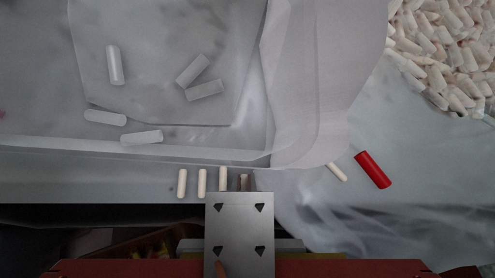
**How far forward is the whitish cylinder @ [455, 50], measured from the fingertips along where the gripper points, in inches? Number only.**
3.8

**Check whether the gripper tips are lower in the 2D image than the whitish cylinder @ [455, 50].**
yes

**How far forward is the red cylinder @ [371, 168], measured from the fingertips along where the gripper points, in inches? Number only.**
1.1

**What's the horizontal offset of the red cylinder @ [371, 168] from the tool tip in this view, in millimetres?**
right 141

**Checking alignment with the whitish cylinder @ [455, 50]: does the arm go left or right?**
right

